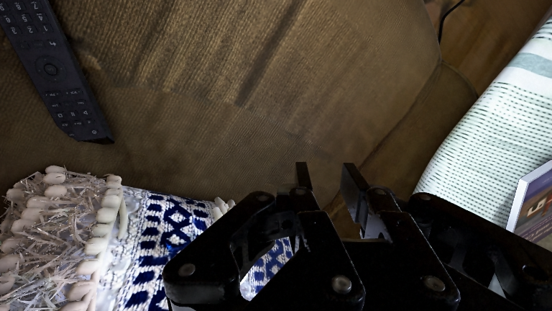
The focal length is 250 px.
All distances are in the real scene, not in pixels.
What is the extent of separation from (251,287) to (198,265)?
9.87 inches

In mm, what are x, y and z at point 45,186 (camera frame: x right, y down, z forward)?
(-257, 34, 282)

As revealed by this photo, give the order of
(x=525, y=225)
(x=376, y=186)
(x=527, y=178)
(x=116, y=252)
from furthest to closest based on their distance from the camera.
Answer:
(x=525, y=225)
(x=527, y=178)
(x=116, y=252)
(x=376, y=186)

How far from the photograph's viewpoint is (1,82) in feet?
0.85

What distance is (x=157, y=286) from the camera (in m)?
0.24

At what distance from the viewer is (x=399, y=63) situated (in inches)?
15.72

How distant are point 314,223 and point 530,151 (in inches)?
19.47

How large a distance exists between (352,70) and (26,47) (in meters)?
0.38

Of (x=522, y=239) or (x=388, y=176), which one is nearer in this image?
(x=522, y=239)

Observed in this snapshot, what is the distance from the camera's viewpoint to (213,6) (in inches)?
10.88

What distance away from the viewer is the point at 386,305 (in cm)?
7.0

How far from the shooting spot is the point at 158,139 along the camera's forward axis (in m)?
0.33

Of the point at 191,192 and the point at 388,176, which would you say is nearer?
the point at 191,192

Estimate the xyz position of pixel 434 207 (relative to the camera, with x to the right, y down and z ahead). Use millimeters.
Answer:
(69, 23, 110)

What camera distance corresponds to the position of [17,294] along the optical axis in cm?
19.3

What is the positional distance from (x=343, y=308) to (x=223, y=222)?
5.4 cm

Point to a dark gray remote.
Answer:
(44, 64)

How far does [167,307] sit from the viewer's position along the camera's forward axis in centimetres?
22.8
